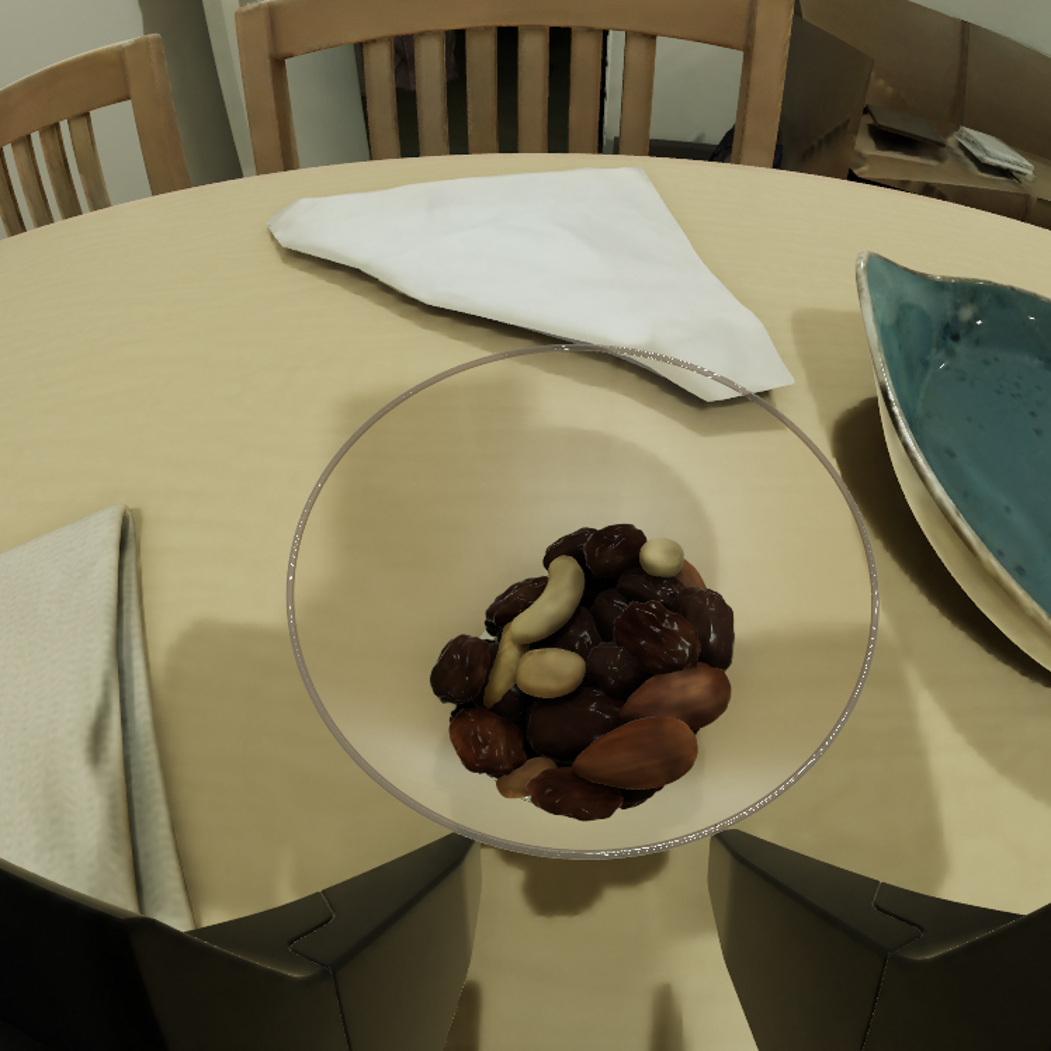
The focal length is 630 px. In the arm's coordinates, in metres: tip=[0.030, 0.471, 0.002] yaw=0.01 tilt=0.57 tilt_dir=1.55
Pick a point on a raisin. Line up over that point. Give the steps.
Raisin: at (713, 637)
Going straight down, the gripper lands at: (586, 879)
Gap right in the image ≈ 0.023 m
Gap up in the image ≈ 0.044 m
Image right, in the arm's axes = (cos(yaw), sin(yaw)) = (cos(0.01), sin(0.01)) = (1.000, 0.010)
Image up, in the arm's axes = (-sin(yaw), cos(yaw)) = (-0.010, 1.000)
Move = gap right · image right + gap up · image up = 0.023 · (1.000, 0.010) + 0.044 · (-0.010, 1.000) = (0.023, 0.044) m
New position = tip + move = (0.030, 0.471) + (0.023, 0.044) = (0.053, 0.515) m
Length of the move = √(0.023² + 0.044²) = 0.050 m
Lined up to begin with (within 0.02 m)? 0.050 ≥ 0.02, so no
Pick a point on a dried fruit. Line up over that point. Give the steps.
Dried fruit: at (654, 637)
Going straight down, the gripper lands at: (586, 879)
Gap right in the image ≈ 0.012 m
Gap up in the image ≈ 0.044 m
Image right, in the arm's axes = (cos(yaw), sin(yaw)) = (cos(0.01), sin(0.01)) = (1.000, 0.010)
Image up, in the arm's axes = (-sin(yaw), cos(yaw)) = (-0.010, 1.000)
Move = gap right · image right + gap up · image up = 0.012 · (1.000, 0.010) + 0.044 · (-0.010, 1.000) = (0.012, 0.044) m
New position = tip + move = (0.030, 0.471) + (0.012, 0.044) = (0.042, 0.515) m
Length of the move = √(0.012² + 0.044²) = 0.046 m
Lined up to begin with (within 0.02 m)? 0.046 ≥ 0.02, so no
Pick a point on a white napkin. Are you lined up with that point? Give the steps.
White napkin: at (531, 228)
Going straight down, the gripper lands at: (586, 879)
Gap right in the image ≈ -0.023 m
Gap up in the image ≈ 0.249 m
Image right, in the arm's axes = (cos(yaw), sin(yaw)) = (cos(0.01), sin(0.01)) = (1.000, 0.010)
Image up, in the arm's axes = (-sin(yaw), cos(yaw)) = (-0.010, 1.000)
Move = gap right · image right + gap up · image up = -0.023 · (1.000, 0.010) + 0.249 · (-0.010, 1.000) = (-0.025, 0.249) m
New position = tip + move = (0.030, 0.471) + (-0.025, 0.249) = (0.005, 0.720) m
Length of the move = √((-0.025)² + 0.249²) = 0.250 m
Lined up (within 0.02 m)? 0.250 ≥ 0.02, so no
